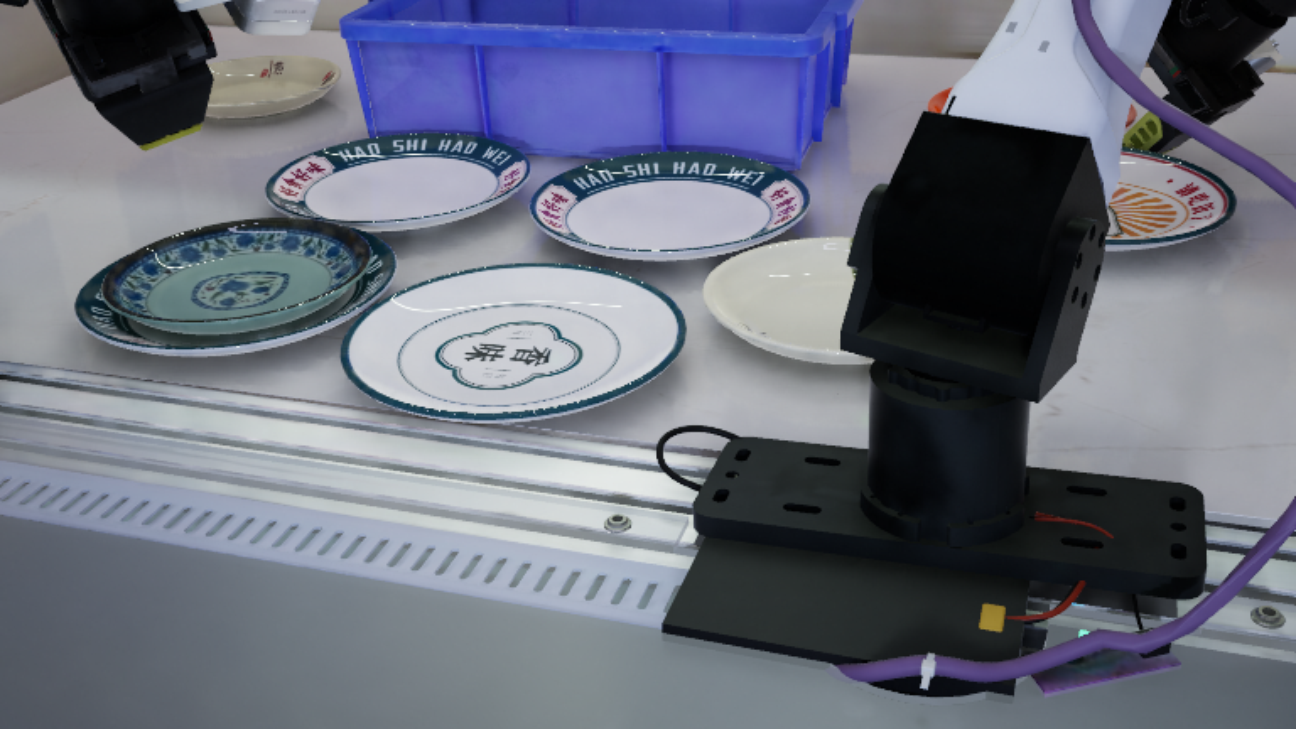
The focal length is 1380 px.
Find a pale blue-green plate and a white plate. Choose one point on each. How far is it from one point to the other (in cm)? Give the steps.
Pale blue-green plate: pixel (274, 262), depth ≈ 84.0 cm
White plate: pixel (316, 189), depth ≈ 96.5 cm
Gap in the image plane ≈ 6.0 cm
Depth gap = 96.5 - 84.0 = 12.5 cm
Total distance = √(gap in the image plane² + depth gap²) = √(6.0² + 12.5²) = 13.9 cm
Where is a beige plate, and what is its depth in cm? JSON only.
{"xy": [274, 78], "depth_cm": 123.6}
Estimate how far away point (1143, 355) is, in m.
0.720
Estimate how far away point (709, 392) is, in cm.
70.1
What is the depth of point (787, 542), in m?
0.557
